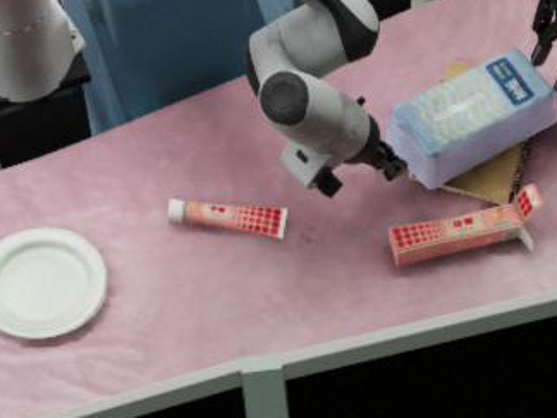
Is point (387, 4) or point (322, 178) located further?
point (387, 4)

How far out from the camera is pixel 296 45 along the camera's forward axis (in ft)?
14.042

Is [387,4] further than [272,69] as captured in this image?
Yes

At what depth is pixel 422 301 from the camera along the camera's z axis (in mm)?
4466

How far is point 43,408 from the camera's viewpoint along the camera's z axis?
4.406 m

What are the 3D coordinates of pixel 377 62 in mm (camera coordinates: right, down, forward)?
(142, -210, 4695)

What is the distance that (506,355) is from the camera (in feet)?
10.921

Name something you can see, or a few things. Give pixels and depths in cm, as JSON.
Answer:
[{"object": "brown notebook", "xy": [487, 186], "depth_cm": 454.9}, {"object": "blue tissue pack", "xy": [513, 112], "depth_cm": 451.0}, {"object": "pink toothpaste tube", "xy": [260, 219], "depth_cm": 454.1}, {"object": "white plate", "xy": [30, 303], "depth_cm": 449.8}]

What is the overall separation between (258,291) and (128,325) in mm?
185

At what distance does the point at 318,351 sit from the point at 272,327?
122.0cm

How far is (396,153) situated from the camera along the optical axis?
15.026 ft

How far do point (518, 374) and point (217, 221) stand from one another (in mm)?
1231

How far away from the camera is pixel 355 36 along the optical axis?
4.261m

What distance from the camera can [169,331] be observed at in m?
4.463

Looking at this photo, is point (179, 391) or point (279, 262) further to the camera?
point (279, 262)

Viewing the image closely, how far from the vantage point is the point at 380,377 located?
3.305 meters

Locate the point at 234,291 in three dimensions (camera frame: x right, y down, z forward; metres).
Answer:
(-0.060, 0.113, 4.493)

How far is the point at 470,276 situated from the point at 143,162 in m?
0.499
